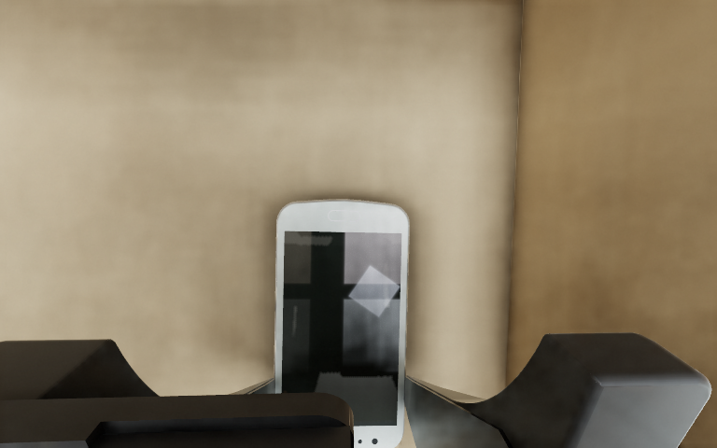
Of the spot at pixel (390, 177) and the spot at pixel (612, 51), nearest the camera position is the spot at pixel (612, 51).
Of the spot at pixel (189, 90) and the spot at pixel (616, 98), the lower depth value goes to the spot at pixel (616, 98).
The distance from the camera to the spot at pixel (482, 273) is 15.8 centimeters.
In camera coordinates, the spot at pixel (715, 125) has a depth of 7.1 centimeters.
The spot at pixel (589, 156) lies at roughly 10.8 centimeters from the camera.
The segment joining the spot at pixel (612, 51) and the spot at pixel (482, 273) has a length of 11.1 centimeters.
